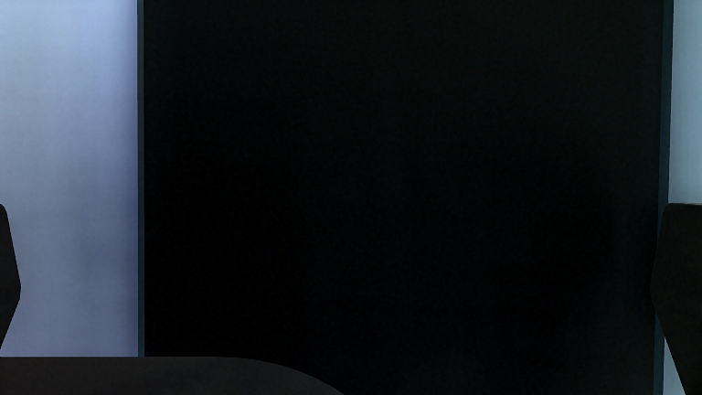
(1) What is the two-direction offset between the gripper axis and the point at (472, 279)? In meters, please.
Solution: In gripper coordinates, pointing the fingers straight at the point at (472, 279) calls for a shift of 0.021 meters right and 0.012 meters down.
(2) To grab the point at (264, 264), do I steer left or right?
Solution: Pretty sure it's left.
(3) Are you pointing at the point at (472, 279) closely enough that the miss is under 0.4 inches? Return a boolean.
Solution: False
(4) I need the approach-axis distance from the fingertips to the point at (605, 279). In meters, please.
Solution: The point at (605, 279): 0.010 meters.
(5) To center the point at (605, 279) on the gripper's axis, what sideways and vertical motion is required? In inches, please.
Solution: In the gripper frame, pointing the fingers straight at the point at (605, 279) calls for a shift of 1.6 inches right and 0.4 inches down.
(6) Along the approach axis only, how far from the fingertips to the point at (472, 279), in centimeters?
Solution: It's 1.2 centimeters.
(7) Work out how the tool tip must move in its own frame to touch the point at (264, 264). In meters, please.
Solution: It's 0.012 meters left, 0.012 meters down and 0.017 meters forward in the gripper's frame.
